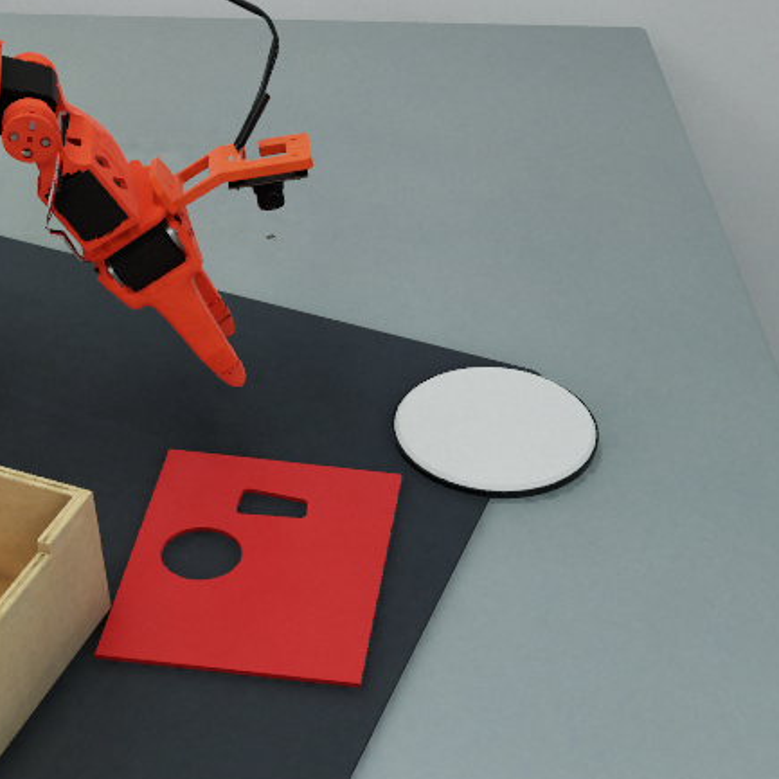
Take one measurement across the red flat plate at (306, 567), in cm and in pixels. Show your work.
Physical size ≈ 11.8 cm
Edge pixels: (131, 553), (381, 581)
Size in the image = √((381 − 131)² + (581 − 553)²) = 252 px
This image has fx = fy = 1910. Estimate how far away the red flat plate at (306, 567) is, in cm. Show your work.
Depth = focal length × physical size / size in the image = 1910 × 11.8 / 252 = 89.4 cm
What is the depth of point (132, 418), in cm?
98.8
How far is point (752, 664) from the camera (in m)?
0.885
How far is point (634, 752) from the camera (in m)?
0.834
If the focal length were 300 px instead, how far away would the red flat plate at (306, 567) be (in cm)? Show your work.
Depth = focal length × physical size / size in the image = 300 × 11.8 / 252 = 14.0 cm
